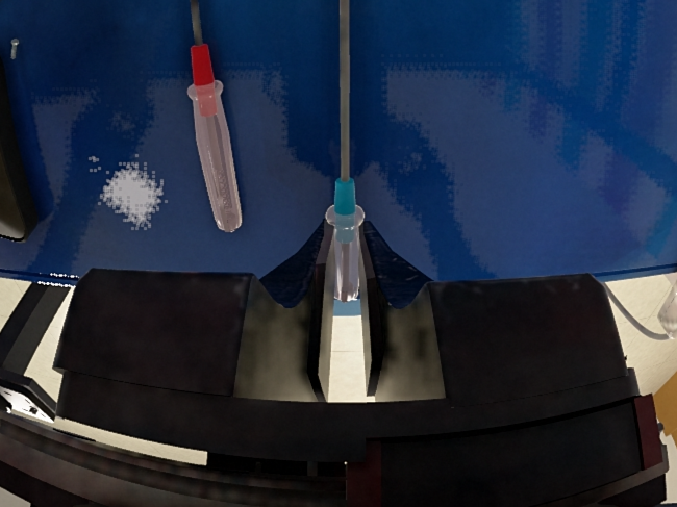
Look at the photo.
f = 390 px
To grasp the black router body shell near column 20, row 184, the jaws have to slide left.
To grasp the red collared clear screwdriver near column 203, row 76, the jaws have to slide left.
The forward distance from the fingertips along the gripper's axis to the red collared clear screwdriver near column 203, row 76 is 3 cm.
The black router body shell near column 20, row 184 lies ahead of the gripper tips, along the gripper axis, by 2 cm.
